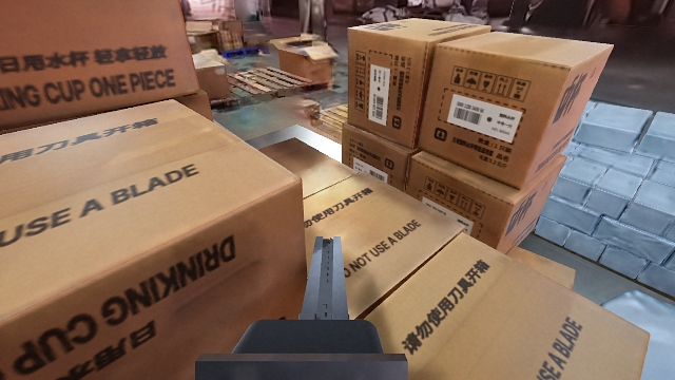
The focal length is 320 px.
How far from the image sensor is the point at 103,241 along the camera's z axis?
90 millimetres

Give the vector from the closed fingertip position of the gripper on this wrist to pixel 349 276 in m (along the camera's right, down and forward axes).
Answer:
(0.013, 0.034, 0.072)

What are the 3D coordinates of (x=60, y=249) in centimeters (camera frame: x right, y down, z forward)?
(-7.7, 1.7, 8.7)

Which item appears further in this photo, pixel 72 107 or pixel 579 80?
pixel 579 80

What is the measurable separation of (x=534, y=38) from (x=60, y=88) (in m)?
0.443

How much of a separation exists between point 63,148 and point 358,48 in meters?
0.336

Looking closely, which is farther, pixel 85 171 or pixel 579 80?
pixel 579 80

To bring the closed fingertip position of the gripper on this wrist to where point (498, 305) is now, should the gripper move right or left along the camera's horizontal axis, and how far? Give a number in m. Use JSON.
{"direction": "right", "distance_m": 0.112}

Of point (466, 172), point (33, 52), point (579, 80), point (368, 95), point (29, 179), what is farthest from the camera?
point (368, 95)

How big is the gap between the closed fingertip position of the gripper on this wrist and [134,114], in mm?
128

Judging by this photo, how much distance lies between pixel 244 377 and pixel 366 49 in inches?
15.79

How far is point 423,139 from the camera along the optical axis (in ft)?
1.268

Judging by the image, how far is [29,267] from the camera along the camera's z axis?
0.270 ft

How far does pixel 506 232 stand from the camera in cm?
33.9

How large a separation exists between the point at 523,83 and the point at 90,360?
13.34 inches

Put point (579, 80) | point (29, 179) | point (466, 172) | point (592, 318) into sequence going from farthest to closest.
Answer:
point (466, 172), point (579, 80), point (592, 318), point (29, 179)

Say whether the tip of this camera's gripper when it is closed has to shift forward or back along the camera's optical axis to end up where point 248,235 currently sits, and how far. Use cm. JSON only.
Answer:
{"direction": "back", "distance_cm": 5.0}

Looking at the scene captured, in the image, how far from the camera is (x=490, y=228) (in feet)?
1.104

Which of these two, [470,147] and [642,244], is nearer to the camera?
[470,147]

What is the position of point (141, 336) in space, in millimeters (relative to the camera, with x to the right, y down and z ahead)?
(-60, 45, 97)

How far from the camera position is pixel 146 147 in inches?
5.48

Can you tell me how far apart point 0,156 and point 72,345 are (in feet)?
0.336

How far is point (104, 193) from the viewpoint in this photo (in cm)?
11.0

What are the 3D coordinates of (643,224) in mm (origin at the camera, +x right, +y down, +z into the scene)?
(1316, 147, 1357)

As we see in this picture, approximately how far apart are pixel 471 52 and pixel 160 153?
0.963ft

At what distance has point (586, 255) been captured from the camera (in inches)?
61.91

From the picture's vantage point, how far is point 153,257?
0.291 feet
